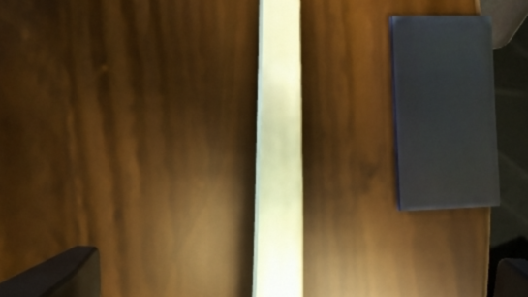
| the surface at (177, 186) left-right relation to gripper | left |
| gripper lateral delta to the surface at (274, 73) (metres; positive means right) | -0.003 |
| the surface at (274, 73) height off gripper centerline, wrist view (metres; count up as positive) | +0.030 |
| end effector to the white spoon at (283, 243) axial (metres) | 0.029 |
